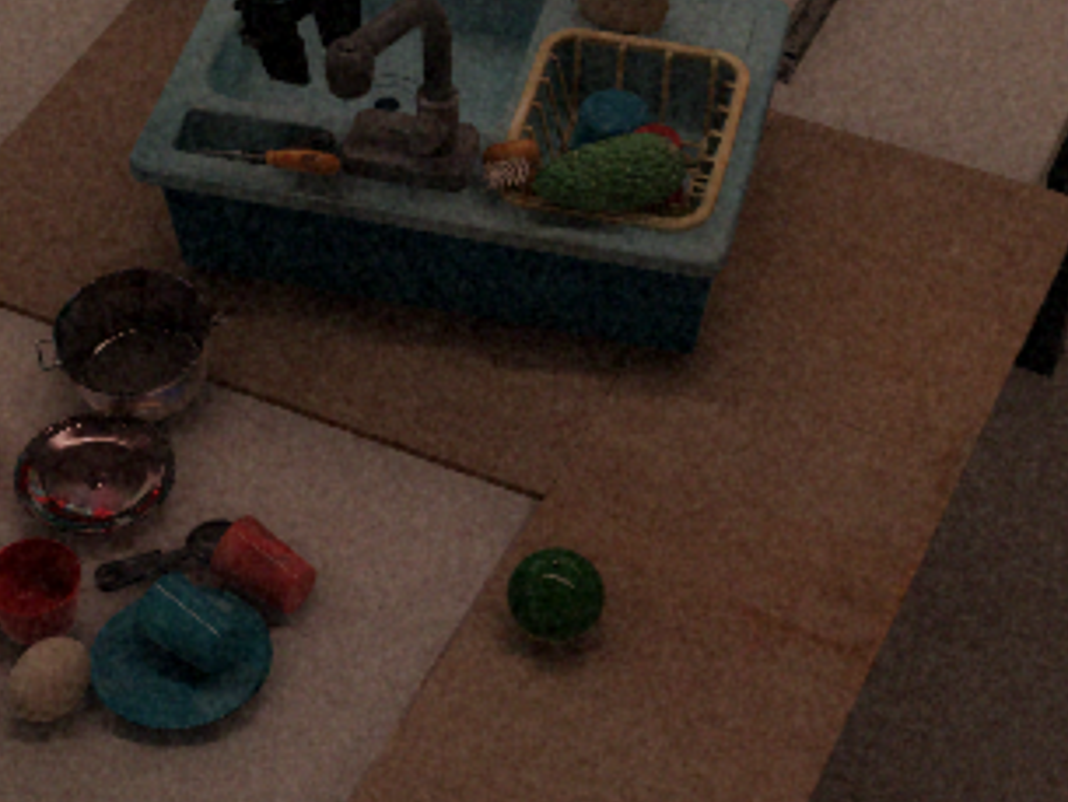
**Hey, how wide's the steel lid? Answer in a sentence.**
A gripper closing on the steel lid needs an opening of about 0.10 m.

